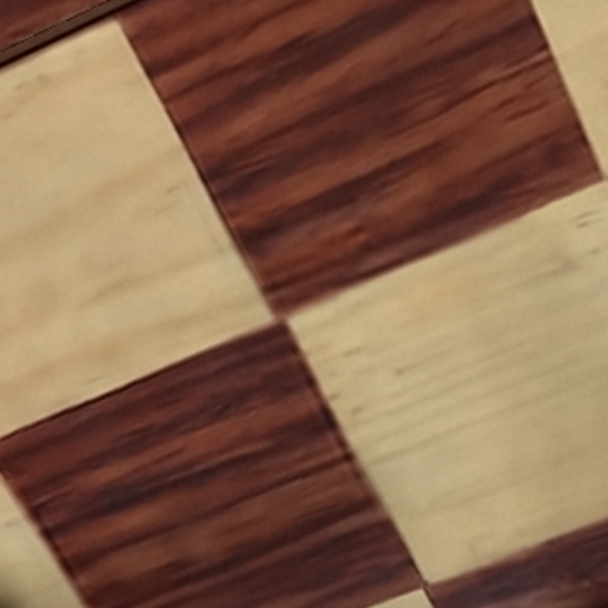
### What distance separates the surface at (276, 339) from the camera in mm?
approx. 120 millimeters

### Estimate depth: the surface at (202, 389). Measure in mm.
approx. 122 millimeters

### Depth reading at the surface at (241, 197) in mm?
approx. 114 millimeters

### What distance is the surface at (368, 314) from the camera at in mm?
approx. 118 millimeters

### Estimate the distance between the camera and the surface at (101, 202). Measure in mm.
approx. 115 millimeters

### The surface at (368, 314) and the surface at (202, 389): distance in mm?
approx. 17 millimeters

### how far between the surface at (210, 208) and the surface at (101, 202)
Measure in mm.
approx. 9 millimeters

